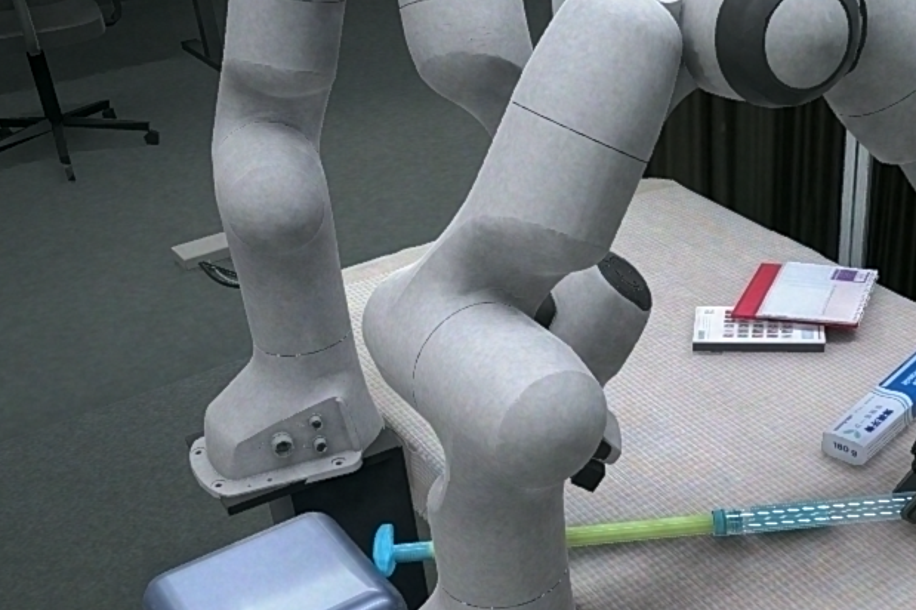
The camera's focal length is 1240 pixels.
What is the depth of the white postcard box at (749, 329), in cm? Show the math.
Physical size ≈ 17.0 cm
Opposite edges: (694, 329), (824, 329)
Size in the image = 824 - 694 = 130 px
Distance from the camera = focal length × physical size / size in the image = 1240 × 17.0 / 130 = 162.2 cm
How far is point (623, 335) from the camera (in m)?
1.121
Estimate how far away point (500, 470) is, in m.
0.860
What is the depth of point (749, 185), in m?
2.386
